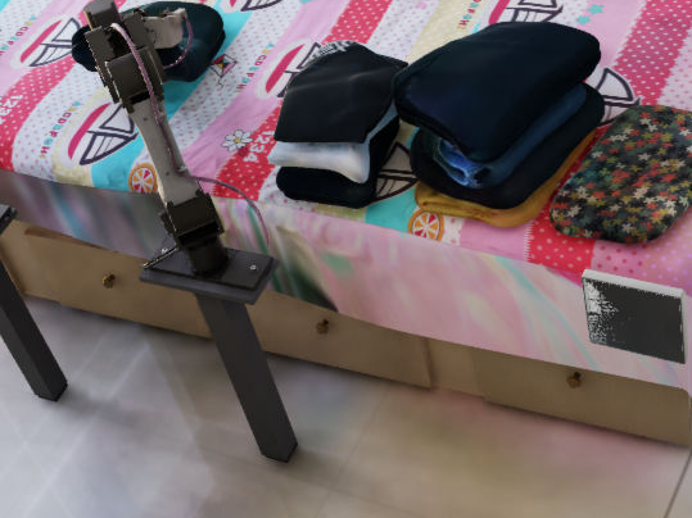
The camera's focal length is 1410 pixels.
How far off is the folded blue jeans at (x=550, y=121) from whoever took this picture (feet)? 7.6ft
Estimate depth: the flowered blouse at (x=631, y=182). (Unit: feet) 7.5ft
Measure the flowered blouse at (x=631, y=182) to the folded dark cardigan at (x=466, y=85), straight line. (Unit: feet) 1.0ft
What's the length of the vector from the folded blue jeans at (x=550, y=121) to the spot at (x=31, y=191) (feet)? 3.6ft
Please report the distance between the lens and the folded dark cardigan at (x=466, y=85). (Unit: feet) 7.6ft
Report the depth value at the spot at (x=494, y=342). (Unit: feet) 8.2ft
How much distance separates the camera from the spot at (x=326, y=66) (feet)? 8.1ft
